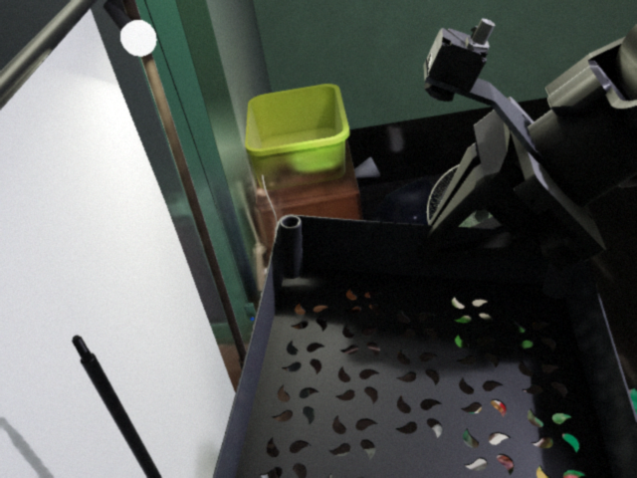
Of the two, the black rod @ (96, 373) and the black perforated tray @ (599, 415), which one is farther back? In this photo, of the black rod @ (96, 373) and the black perforated tray @ (599, 415), the more distant one is the black rod.
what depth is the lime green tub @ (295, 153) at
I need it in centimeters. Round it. Looking through the camera, the lime green tub @ (295, 153) is about 202 centimeters away.
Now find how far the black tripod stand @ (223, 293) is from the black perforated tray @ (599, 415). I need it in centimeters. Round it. In the real scene, the black perforated tray @ (599, 415) and the black tripod stand @ (223, 293) are separated by 105 centimeters, point to point.
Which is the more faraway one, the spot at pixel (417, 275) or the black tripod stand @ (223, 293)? Of the spot at pixel (417, 275) and the black tripod stand @ (223, 293), the one sitting further away is the black tripod stand @ (223, 293).
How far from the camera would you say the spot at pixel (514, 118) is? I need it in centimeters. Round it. From where the picture was taken, the spot at pixel (514, 118) is about 33 centimeters away.
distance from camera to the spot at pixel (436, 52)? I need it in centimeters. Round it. The spot at pixel (436, 52) lies at roughly 31 centimeters from the camera.
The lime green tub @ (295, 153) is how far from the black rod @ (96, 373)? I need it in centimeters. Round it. The Euclidean distance from the black rod @ (96, 373) to the lime green tub @ (295, 153) measures 158 centimeters.
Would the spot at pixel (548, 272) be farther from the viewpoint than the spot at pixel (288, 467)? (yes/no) yes
